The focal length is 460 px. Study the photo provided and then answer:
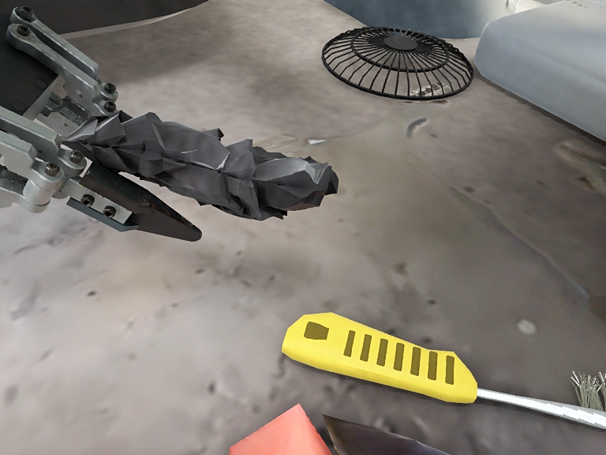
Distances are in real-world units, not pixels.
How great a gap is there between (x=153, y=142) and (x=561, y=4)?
1.805ft

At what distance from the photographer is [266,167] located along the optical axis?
21.0 cm

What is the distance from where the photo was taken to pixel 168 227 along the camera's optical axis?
0.728 ft

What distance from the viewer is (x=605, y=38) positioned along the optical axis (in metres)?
0.474

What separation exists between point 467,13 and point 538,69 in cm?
15.5

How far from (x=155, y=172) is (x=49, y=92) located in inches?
2.70

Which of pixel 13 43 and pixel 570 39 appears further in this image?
pixel 570 39

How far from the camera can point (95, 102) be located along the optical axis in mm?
219

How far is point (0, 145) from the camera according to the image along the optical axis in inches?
6.63

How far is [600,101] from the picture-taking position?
1.326 ft

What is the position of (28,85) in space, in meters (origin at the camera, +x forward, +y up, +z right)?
(0.198, 0.060, -0.117)

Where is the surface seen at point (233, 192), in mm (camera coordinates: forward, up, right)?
(205, 15, -31)

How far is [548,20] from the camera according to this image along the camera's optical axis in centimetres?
50.0

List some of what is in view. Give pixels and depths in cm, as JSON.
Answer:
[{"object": "black wire guard", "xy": [391, 42], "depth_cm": 49.6}, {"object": "black crumpled rag", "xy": [253, 193], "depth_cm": 20.1}]

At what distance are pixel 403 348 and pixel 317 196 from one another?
0.093 metres

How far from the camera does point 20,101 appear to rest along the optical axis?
0.626ft

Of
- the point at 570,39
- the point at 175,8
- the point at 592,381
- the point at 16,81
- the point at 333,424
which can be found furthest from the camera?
the point at 570,39

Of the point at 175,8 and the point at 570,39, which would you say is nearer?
the point at 175,8
